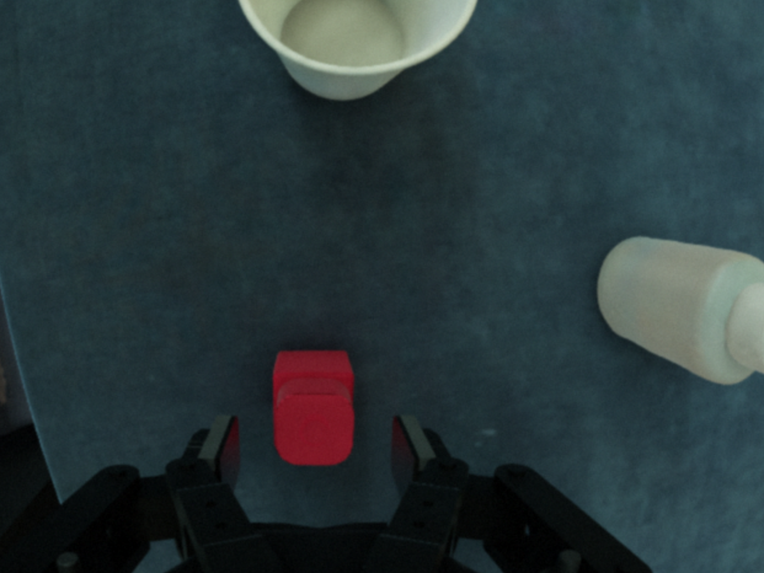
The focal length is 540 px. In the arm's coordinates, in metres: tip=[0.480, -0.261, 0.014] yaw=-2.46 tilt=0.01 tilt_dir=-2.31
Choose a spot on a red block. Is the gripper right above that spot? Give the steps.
Red block: pixel (315, 417)
Going straight down, the gripper lands at: (315, 433)
Gap right in the image ≈ 0.000 m
Gap up in the image ≈ 0.006 m
Image right, in the arm's axes = (cos(yaw), sin(yaw)) = (cos(-2.46), sin(-2.46)) = (-0.777, -0.630)
Image up, in the arm's axes = (-sin(yaw), cos(yaw)) = (0.630, -0.777)
Move = gap right × image right + gap up × image up = 0.000 × (-0.777, -0.630) + 0.006 × (0.630, -0.777) = (0.004, -0.005) m
New position = tip + move = (0.480, -0.261) + (0.004, -0.005) = (0.484, -0.266) m
Length of the move = √(0.004² + (-0.005)²) = 0.006 m
Lined up (within 0.02 m)? 0.006 < 0.02, so yes
